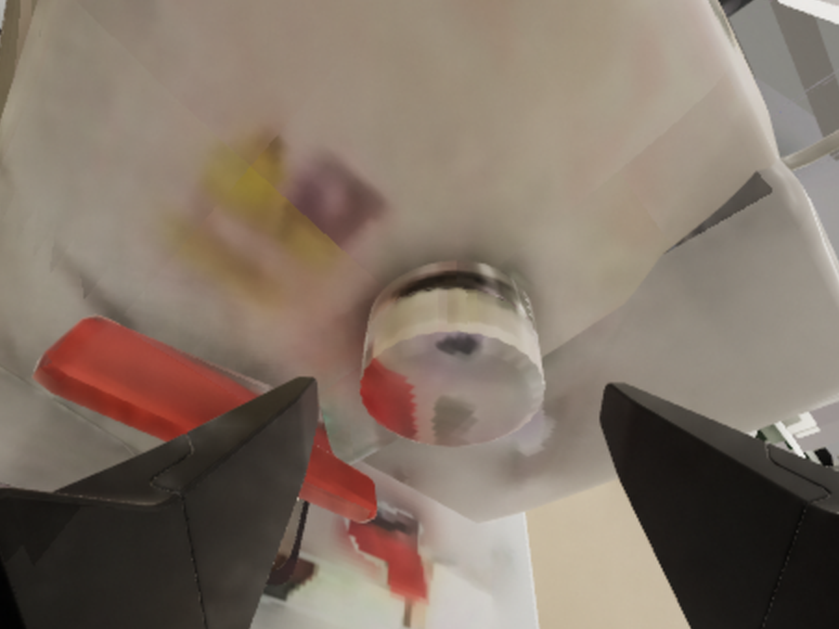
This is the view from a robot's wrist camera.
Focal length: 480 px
In this wrist-cam shot, is the spot at pixel (617, 255) on the left or the right side of the fingers?
Right
How far in front of the end effector tip, along its axis, is the spot at pixel (617, 255)?
~2.4 cm
